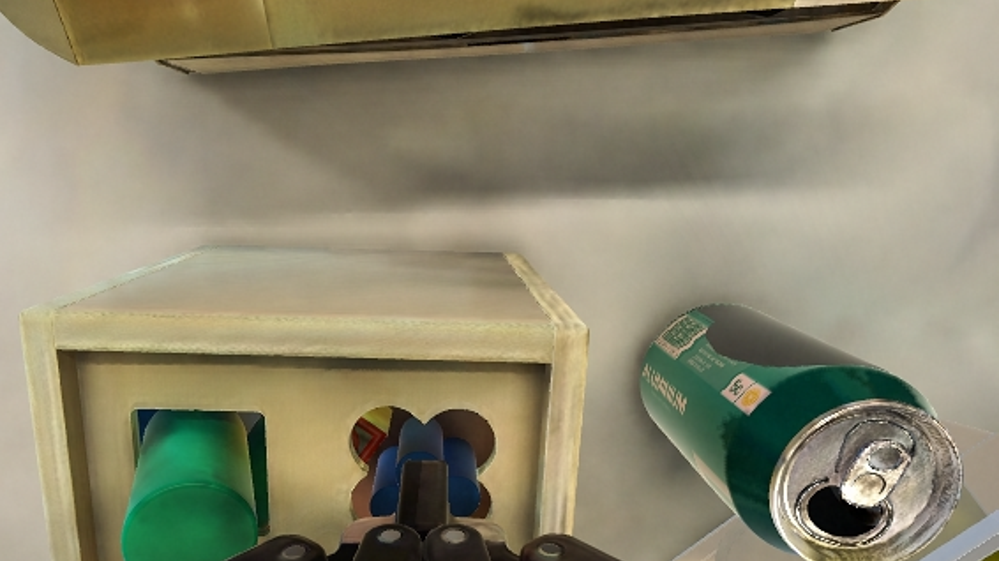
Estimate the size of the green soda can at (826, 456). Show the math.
True span ≈ 11.8 cm
Edges: (642, 364), (950, 518)
Span in the image = √((950 − 642)² + (518 − 364)²) = 344 px
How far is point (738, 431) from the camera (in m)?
0.215
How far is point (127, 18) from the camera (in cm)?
18.5
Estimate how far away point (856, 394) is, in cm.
20.0
